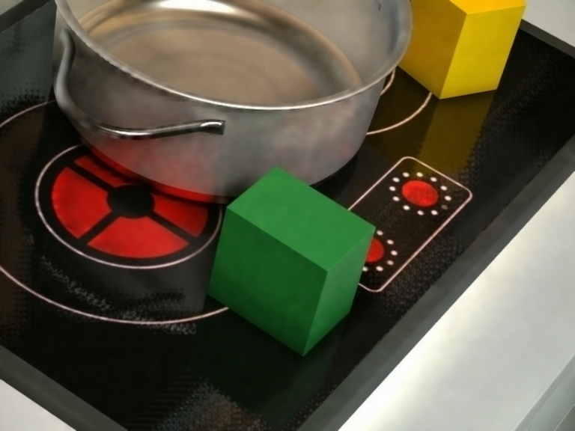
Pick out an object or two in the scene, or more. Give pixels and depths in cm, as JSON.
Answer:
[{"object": "green block", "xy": [298, 267], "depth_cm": 52.2}]

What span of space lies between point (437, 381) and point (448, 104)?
134mm

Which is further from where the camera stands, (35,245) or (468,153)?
(468,153)

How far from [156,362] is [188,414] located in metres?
0.021

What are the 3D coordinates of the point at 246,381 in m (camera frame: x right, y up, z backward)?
(-0.012, -0.050, -0.530)

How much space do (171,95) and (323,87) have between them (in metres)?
0.104

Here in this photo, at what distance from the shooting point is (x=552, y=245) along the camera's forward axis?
23.85 inches

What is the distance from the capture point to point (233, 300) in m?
0.547

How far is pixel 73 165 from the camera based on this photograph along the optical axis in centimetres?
58.4

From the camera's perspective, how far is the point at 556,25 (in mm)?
701

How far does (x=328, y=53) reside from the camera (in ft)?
2.115

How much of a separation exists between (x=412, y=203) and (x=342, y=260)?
0.086 metres

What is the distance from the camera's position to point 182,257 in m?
0.563

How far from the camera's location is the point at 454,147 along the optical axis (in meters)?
0.628

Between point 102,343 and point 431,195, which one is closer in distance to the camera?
point 102,343

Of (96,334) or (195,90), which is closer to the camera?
(96,334)

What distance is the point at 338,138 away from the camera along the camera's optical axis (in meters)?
0.576

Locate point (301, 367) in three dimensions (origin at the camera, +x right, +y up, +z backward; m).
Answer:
(0.004, -0.046, -0.538)
